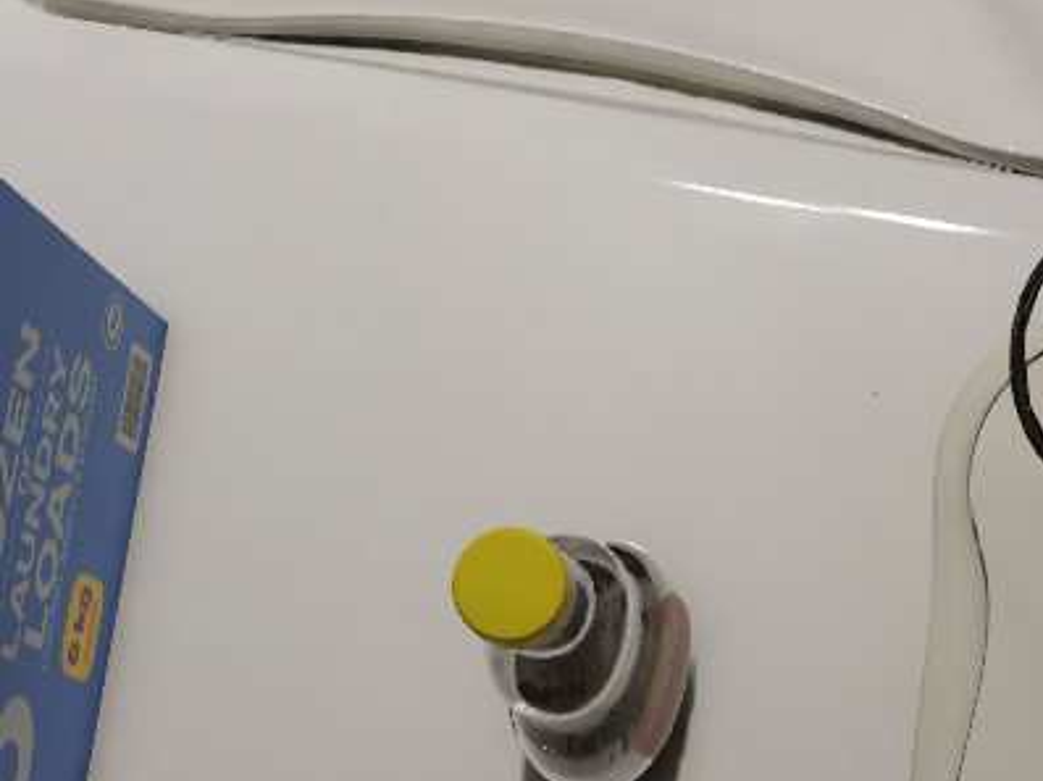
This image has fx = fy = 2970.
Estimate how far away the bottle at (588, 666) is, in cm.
116.3
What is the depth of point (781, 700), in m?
1.234
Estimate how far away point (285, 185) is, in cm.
126.7
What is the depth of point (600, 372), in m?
1.251
